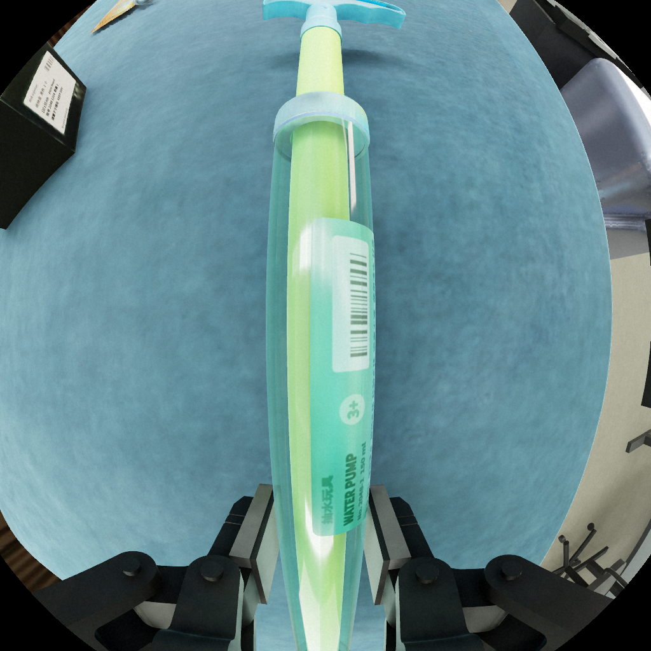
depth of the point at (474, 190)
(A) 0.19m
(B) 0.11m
B
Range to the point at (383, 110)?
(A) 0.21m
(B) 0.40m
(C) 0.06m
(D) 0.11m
D
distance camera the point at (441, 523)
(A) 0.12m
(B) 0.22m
A
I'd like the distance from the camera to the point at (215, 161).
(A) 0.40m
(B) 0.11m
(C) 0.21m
B
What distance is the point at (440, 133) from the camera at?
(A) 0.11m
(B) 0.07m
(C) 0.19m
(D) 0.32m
A
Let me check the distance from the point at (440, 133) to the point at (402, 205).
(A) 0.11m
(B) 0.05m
B
